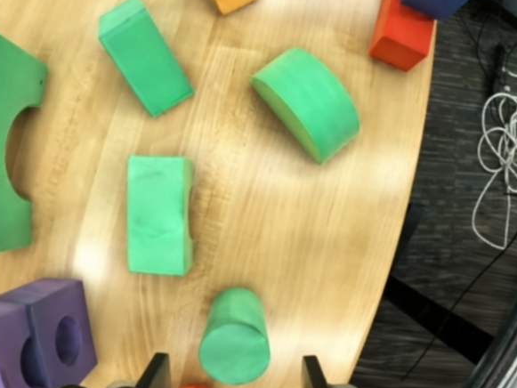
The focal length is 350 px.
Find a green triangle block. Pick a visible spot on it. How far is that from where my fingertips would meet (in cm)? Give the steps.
Where the fingertips would meet: at (236, 368), depth ~ 15.1 cm
Green triangle block: at (141, 66), depth ~ 22.6 cm
Forward = object depth - fingertip depth = 22.6 - 15.1 = 7.5 cm
Right of the fingertips ~ -6.7 cm
Down from the fingertips ~ -16.6 cm
Straight-line distance = sqrt(forward**2 + right**2 + down**2) = sqrt(7.5**2 + (-6.7)**2 + (-16.6)**2) = 19.4 cm
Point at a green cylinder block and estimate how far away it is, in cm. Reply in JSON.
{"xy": [224, 348], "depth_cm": 16.2}
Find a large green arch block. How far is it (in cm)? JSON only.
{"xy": [4, 216], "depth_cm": 20.5}
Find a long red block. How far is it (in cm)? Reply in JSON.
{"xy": [398, 41], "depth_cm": 21.9}
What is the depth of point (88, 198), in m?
0.245
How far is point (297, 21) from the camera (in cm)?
26.1
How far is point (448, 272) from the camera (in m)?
1.159
